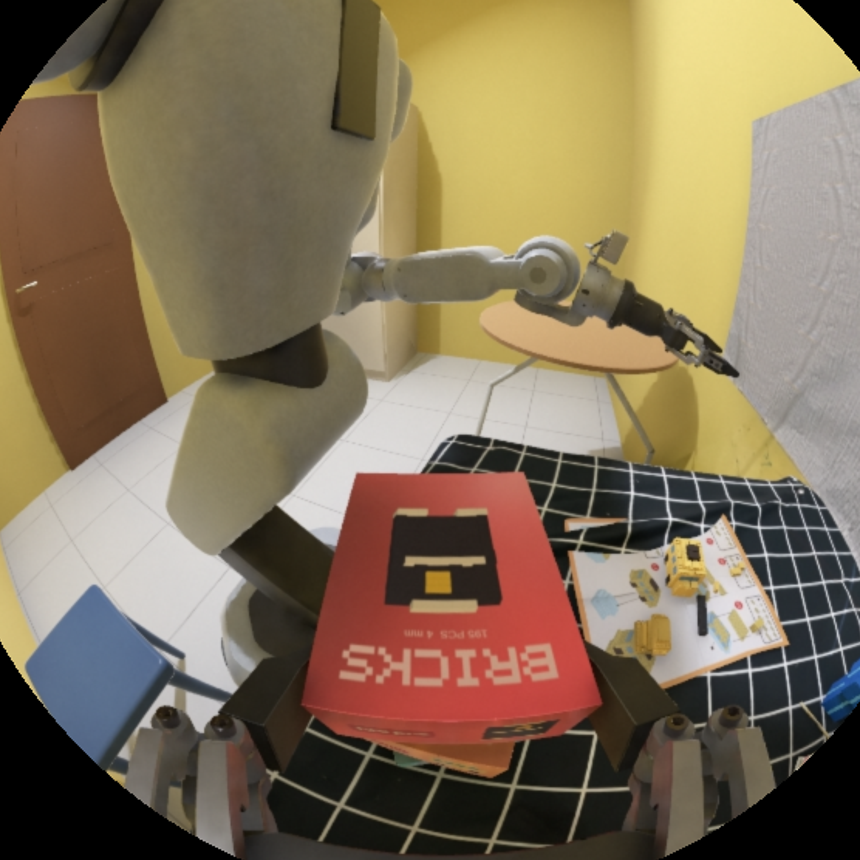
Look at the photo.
> What's the sideways correction so the jaws line up with the yellow toy brick minibus seen at [676, 559]?
(A) right 18.8 cm
(B) left 18.8 cm
(A) right 18.8 cm
> Under 10 cm from my fingertips to the paper instruction manual seen at [633, 582]?
(A) No
(B) Yes
(A) No
> How far forward of the tool tip is the yellow toy brick minibus seen at [676, 559], along the tool axis?
(A) 12.8 cm
(B) 27.1 cm
(C) 57.1 cm
(A) 12.8 cm
